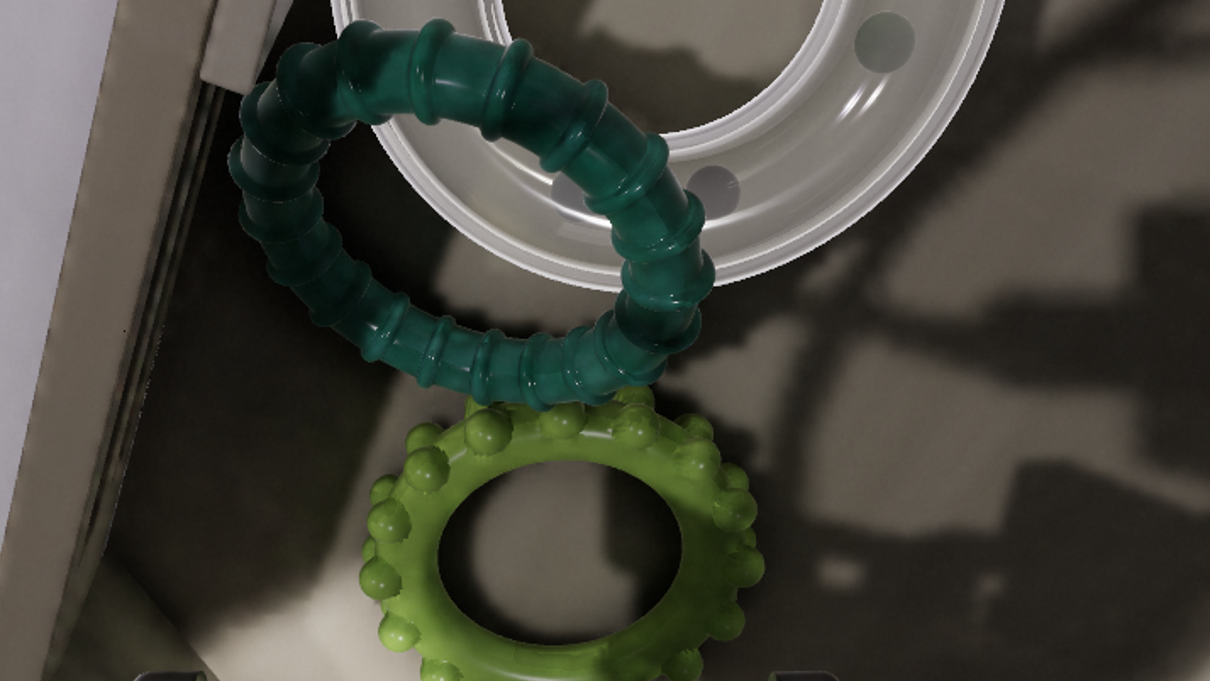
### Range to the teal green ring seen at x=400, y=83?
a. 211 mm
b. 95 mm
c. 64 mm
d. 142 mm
d

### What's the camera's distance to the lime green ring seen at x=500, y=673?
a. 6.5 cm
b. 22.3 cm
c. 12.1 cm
b

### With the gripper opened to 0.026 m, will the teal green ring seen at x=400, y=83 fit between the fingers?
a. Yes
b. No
b

